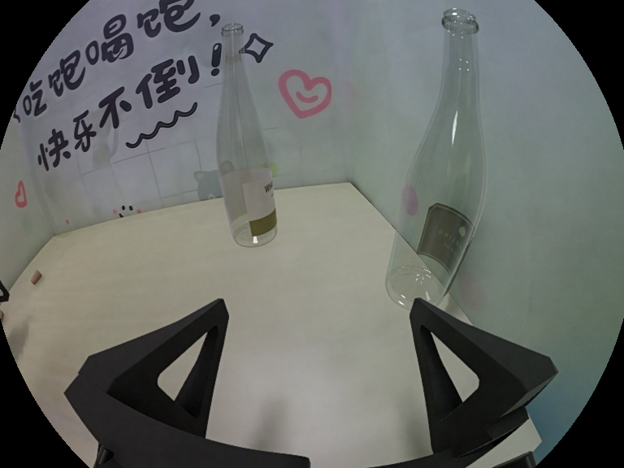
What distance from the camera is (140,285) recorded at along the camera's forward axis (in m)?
0.252

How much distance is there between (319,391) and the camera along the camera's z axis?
0.508 ft

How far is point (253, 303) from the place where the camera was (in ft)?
0.782

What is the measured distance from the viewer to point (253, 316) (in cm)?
22.3

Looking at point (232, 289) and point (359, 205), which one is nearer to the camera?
point (232, 289)

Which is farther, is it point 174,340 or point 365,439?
point 365,439

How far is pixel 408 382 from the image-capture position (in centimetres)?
15.3

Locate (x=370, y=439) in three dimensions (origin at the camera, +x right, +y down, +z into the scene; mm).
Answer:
(45, 158, 115)

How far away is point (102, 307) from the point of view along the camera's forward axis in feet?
0.682

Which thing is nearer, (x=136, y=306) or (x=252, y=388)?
(x=252, y=388)

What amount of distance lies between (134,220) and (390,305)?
566 millimetres

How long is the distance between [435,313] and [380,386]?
12.2cm

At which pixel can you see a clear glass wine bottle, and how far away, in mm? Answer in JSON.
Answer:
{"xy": [254, 173], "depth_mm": 264}

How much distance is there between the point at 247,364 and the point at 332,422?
0.092 meters

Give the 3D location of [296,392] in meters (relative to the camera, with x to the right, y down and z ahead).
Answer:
(-0.013, 0.134, 0.154)

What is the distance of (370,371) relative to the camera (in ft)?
0.549

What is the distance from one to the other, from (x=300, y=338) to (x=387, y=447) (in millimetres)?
132

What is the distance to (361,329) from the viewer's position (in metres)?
0.207
